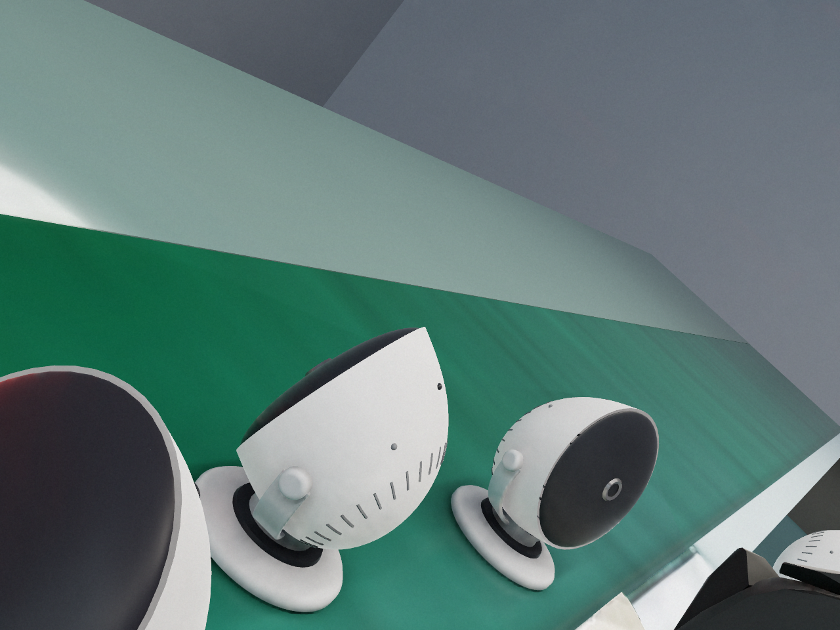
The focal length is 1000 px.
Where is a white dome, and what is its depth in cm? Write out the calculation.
Location: (596, 451)
Edge pixels: (483, 556), (632, 406)
Span in pixels = √((632 − 483)² + (556 − 406)²) = 211 px
Actual span ≈ 14.7 cm
Distance from the camera = focal length × actual span ÷ span in pixels = 1000 × 14.7 ÷ 211 = 69.7 cm
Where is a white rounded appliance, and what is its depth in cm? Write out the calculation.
Location: (362, 400)
Edge pixels: (229, 576), (438, 361)
Span in pixels = √((438 − 229)² + (576 − 361)²) = 300 px
Actual span ≈ 14.6 cm
Distance from the camera = focal length × actual span ÷ span in pixels = 1000 × 14.6 ÷ 300 = 48.7 cm
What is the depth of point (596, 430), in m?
0.671
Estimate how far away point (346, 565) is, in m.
0.574
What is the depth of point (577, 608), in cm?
74.4
